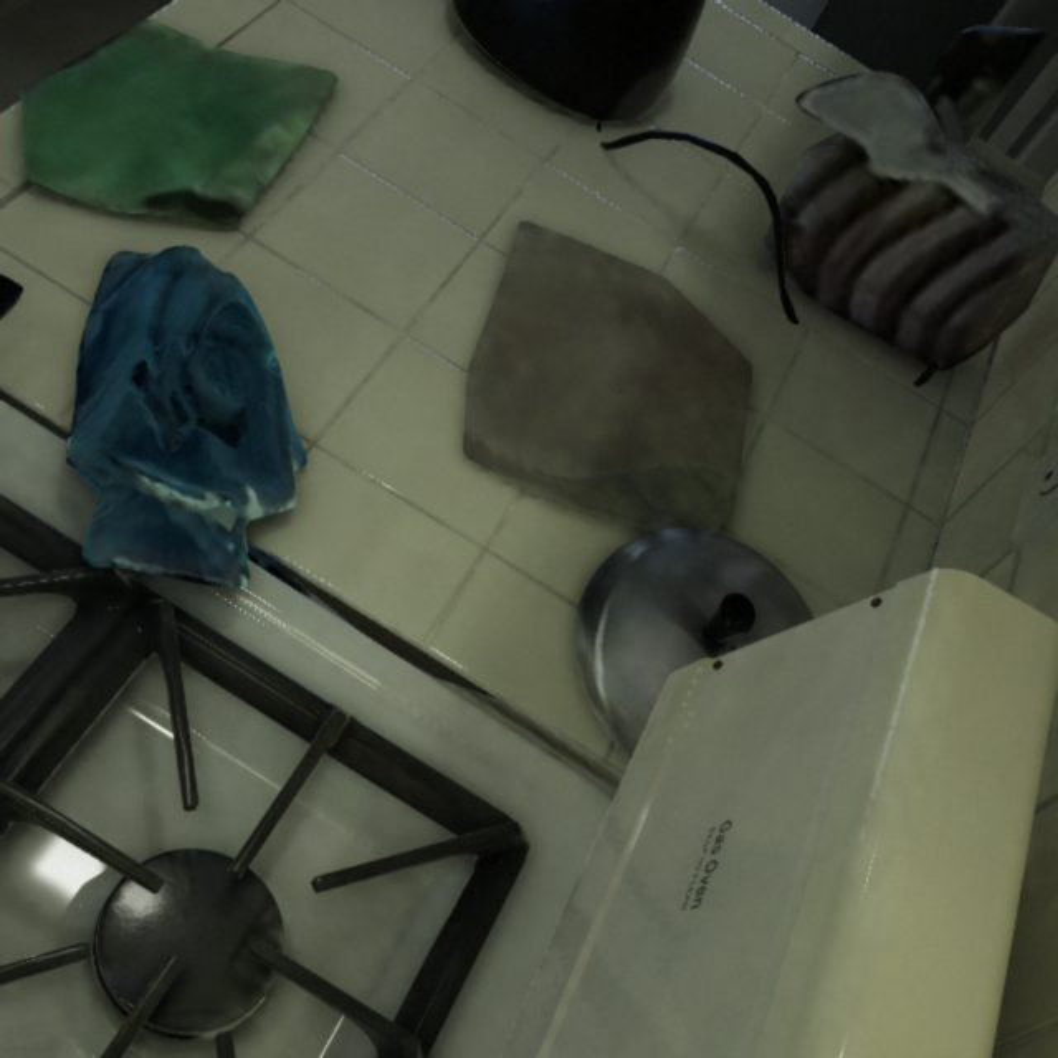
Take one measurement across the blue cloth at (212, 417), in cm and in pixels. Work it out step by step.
True size ≈ 11.3 cm
Edge pixels: (74, 401), (295, 427)
Size in the image = √((295 - 74)² + (427 - 401)²) = 223 px
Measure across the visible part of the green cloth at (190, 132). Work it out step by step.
True size ≈ 15.6 cm
Edge pixels: (28, 86), (285, 159)
Size in the image = √((285 - 28)² + (159 - 86)²) = 267 px
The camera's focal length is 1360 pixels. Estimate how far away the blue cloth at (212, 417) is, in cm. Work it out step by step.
Distance = focal length × true size / size in the image = 1360 × 11.3 / 223 = 68.9 cm
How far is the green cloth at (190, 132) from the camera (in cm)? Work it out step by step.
Distance = focal length × true size / size in the image = 1360 × 15.6 / 267 = 79.5 cm
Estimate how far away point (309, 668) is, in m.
0.688
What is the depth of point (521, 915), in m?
0.658
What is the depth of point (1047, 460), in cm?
76.2
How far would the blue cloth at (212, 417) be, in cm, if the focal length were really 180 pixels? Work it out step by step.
Distance = focal length × true size / size in the image = 180 × 11.3 / 223 = 9.1 cm
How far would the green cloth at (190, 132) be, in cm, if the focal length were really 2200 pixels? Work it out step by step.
Distance = focal length × true size / size in the image = 2200 × 15.6 / 267 = 128.5 cm
